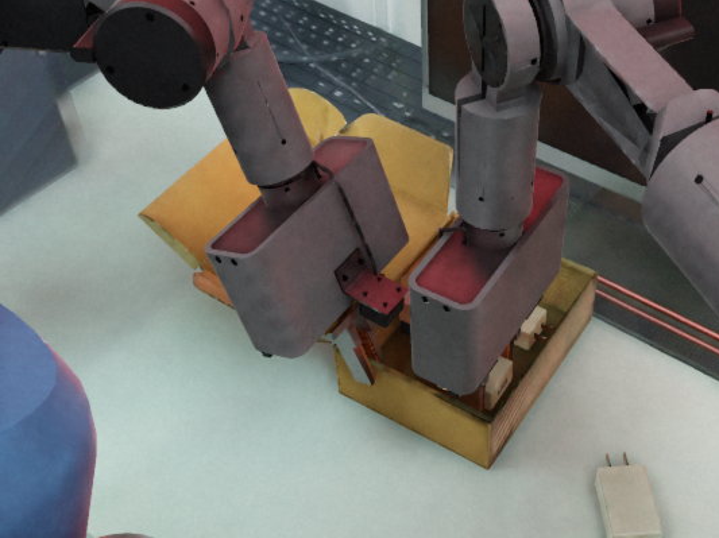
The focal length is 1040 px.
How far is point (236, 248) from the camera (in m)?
0.64
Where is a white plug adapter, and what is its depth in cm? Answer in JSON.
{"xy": [626, 502], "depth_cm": 71.3}
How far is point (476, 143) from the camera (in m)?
0.57
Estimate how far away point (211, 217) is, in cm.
82.8
